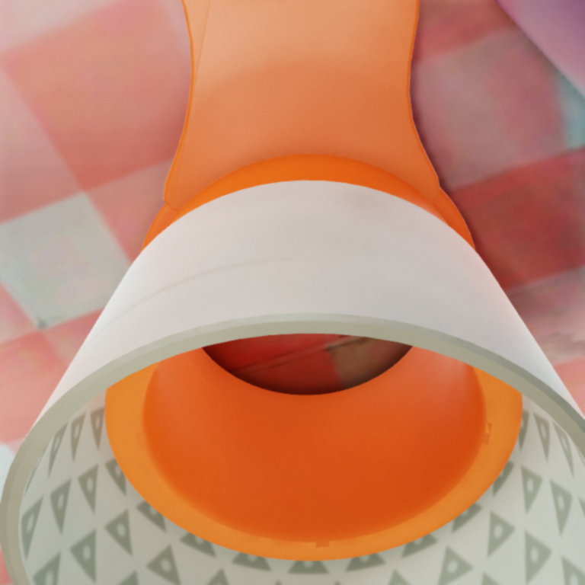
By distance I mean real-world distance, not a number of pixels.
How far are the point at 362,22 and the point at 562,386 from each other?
7.3cm

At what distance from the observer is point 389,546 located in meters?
0.118

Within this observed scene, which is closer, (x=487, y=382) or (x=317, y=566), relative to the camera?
(x=487, y=382)

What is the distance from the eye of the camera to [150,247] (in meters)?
0.097

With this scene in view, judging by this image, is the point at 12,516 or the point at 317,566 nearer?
the point at 12,516

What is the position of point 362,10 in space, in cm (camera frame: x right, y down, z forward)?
(1.3, -5.1, 10.4)

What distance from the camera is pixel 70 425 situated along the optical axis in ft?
0.293

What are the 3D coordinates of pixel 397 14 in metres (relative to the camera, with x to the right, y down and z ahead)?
(0.019, -0.050, 0.104)

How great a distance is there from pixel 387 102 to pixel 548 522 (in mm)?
79

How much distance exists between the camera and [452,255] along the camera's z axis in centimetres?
8.3

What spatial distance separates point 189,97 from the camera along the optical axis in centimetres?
11.3

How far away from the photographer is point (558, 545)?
3.42 inches

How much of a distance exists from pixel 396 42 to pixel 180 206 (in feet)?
0.178

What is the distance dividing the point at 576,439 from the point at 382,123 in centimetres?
7.2

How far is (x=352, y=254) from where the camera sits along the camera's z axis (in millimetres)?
71

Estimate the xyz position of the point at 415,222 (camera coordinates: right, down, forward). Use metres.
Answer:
(0.019, -0.011, 0.089)

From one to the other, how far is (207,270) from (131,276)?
2.3cm

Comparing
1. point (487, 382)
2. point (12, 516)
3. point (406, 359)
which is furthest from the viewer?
point (406, 359)

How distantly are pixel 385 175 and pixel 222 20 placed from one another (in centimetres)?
4.2

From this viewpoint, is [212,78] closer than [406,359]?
Yes

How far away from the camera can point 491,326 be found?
0.066 m

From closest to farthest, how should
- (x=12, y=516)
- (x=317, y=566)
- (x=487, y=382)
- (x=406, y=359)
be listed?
1. (x=12, y=516)
2. (x=487, y=382)
3. (x=317, y=566)
4. (x=406, y=359)

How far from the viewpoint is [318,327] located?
0.059 m
